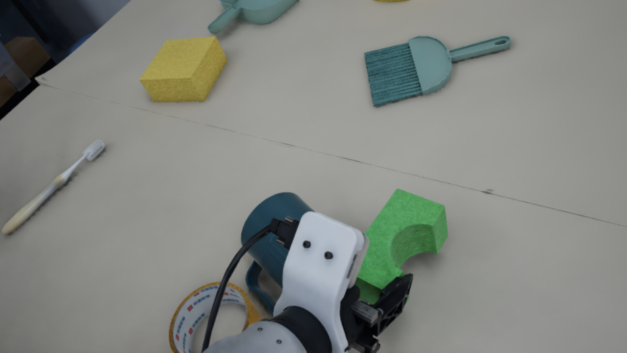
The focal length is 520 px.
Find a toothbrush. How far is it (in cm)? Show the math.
Location: (59, 179)
Opposite edges: (3, 233), (89, 151)
Size in pixels = sqrt((89 - 3)**2 + (233 - 151)**2) = 119 px
Physical size ~ 16.4 cm
Distance = focal length * physical size / size in pixels = 520 * 16.4 / 119 = 71.7 cm
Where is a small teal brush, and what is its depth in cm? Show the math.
Location: (386, 71)
Opposite edges: (368, 77), (510, 45)
Size in pixels = sqrt((510 - 368)**2 + (77 - 45)**2) = 146 px
Physical size ~ 19.1 cm
Distance = focal length * physical size / size in pixels = 520 * 19.1 / 146 = 68.0 cm
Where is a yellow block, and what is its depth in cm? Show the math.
Location: (176, 66)
Opposite edges: (142, 73), (223, 67)
Size in pixels = sqrt((223 - 142)**2 + (73 - 67)**2) = 81 px
Physical size ~ 12.7 cm
Distance = focal length * physical size / size in pixels = 520 * 12.7 / 81 = 81.5 cm
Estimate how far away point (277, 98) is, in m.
0.769
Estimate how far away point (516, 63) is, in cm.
67.5
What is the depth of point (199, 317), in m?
0.553
